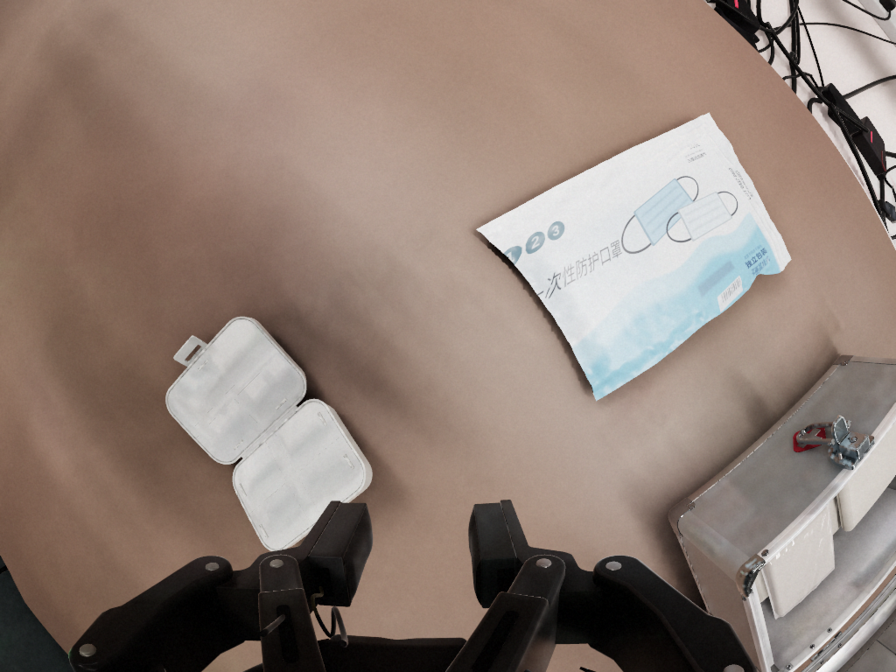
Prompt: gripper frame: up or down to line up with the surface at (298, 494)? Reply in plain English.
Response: In the tool frame, pointing straight at the surface at (298, 494) requires the gripper to move down.

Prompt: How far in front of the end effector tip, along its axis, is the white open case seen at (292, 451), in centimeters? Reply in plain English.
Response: To be level with the white open case seen at (292, 451), the gripper must still advance 12.0 centimeters.

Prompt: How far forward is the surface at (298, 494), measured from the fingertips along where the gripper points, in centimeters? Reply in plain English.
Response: Counting only the direction the gripper points, the surface at (298, 494) is ahead of the jaw tips by 10.9 centimeters.

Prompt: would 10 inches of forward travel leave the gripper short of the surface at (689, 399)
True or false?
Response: False.

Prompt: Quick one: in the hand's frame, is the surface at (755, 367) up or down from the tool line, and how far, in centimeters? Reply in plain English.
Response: For the arm to point straight at the surface at (755, 367), its up/down shift in the gripper's frame is 4.9 centimeters up.

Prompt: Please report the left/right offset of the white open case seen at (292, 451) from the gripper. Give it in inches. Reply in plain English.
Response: Laterally, the white open case seen at (292, 451) lies away from the gripper tips by 4.0 inches to the left.

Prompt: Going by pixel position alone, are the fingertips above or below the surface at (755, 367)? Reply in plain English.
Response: In the camera image, the fingertips are below the surface at (755, 367).

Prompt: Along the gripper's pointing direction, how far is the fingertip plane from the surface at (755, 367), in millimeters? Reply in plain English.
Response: The axial distance from the jaws to the surface at (755, 367) is 140 millimeters.

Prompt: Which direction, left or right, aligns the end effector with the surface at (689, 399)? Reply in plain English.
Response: The surface at (689, 399) is positioned to the gripper's right.

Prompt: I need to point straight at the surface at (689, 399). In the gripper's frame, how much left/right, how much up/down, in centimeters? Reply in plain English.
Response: The alignment correction needed for the surface at (689, 399) in the gripper frame is 20.3 centimeters to the right and 2.5 centimeters up.

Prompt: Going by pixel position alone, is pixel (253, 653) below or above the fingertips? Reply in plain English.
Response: In the frame, pixel (253, 653) is below the fingertips.

